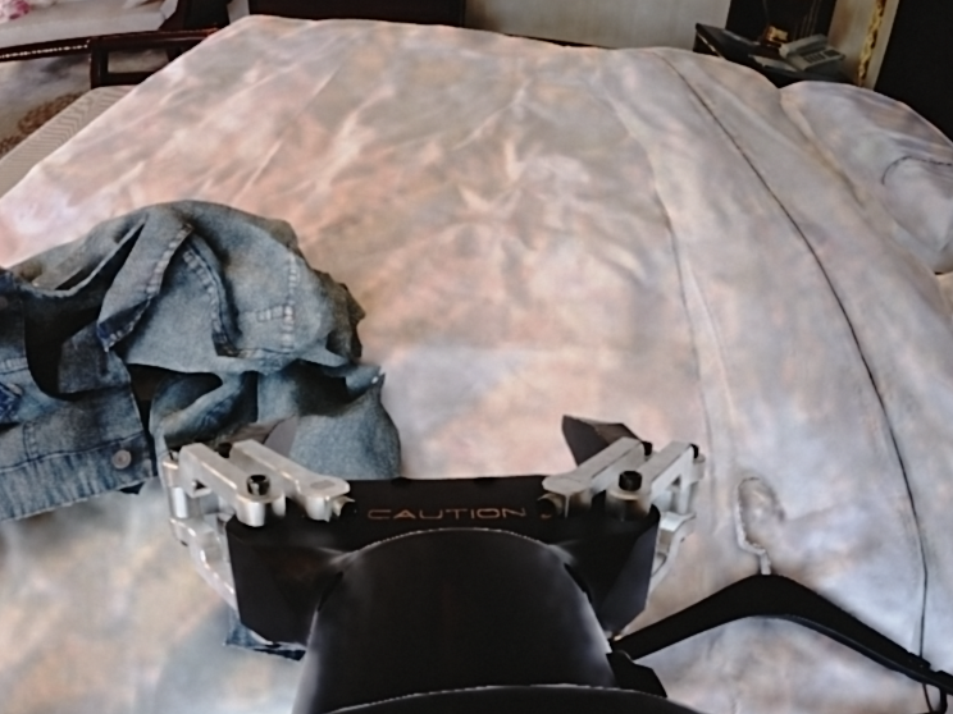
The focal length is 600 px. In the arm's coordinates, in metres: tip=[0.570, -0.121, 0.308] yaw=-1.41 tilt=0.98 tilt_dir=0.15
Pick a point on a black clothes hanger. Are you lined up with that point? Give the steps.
Black clothes hanger: at (826, 616)
Going straight down, the gripper lands at: (410, 623)
Gap right in the image ≈ 0.330 m
Gap up in the image ≈ -0.040 m
Image right, in the arm's axes = (cos(yaw), sin(yaw)) = (cos(-1.41), sin(-1.41)) = (0.160, -0.987)
Image up, in the arm's axes = (-sin(yaw), cos(yaw)) = (0.987, 0.160)
Move = gap right × image right + gap up × image up = 0.330 × (0.160, -0.987) + (-0.040) × (0.987, 0.160) = (0.013, -0.332) m
New position = tip + move = (0.570, -0.121) + (0.013, -0.332) = (0.583, -0.453) m
Length of the move = √(0.013² + (-0.332)²) = 0.332 m
Lined up (within 0.02 m)? 0.332 ≥ 0.02, so no
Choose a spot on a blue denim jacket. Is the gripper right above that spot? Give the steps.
Blue denim jacket: at (49, 367)
Going straight down, the gripper lands at: (410, 623)
Gap right in the image ≈ -0.349 m
Gap up in the image ≈ 0.196 m
Image right, in the arm's axes = (cos(yaw), sin(yaw)) = (cos(-1.41), sin(-1.41)) = (0.160, -0.987)
Image up, in the arm's axes = (-sin(yaw), cos(yaw)) = (0.987, 0.160)
Move = gap right × image right + gap up × image up = -0.349 × (0.160, -0.987) + 0.196 × (0.987, 0.160) = (0.138, 0.376) m
New position = tip + move = (0.570, -0.121) + (0.138, 0.376) = (0.708, 0.255) m
Length of the move = √(0.138² + 0.376²) = 0.401 m
Lined up (within 0.02 m)? 0.401 ≥ 0.02, so no
